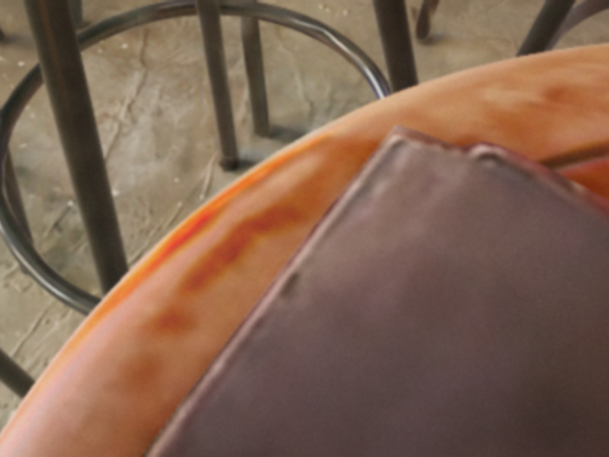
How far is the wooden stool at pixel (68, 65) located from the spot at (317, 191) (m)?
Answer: 0.327
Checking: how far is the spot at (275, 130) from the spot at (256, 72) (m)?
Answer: 0.118
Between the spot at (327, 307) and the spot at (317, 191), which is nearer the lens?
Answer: spot at (327, 307)
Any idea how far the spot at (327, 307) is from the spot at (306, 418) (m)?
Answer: 0.021
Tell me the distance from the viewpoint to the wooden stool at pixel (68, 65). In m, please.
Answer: 0.445
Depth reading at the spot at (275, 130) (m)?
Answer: 1.155
